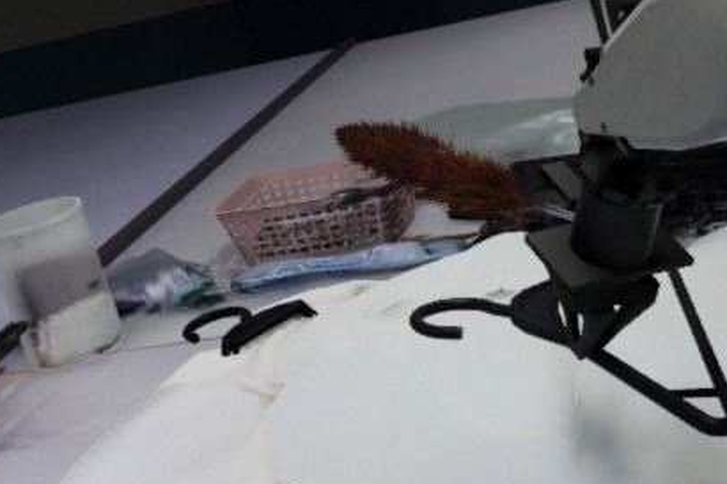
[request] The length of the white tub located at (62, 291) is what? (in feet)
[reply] About 0.8 feet
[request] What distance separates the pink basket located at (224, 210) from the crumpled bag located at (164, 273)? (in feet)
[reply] About 0.6 feet
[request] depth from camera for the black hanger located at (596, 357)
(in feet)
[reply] About 2.9 feet
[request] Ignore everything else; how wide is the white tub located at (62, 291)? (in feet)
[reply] About 0.5 feet
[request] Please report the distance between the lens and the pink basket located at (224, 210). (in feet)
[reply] About 6.3 feet
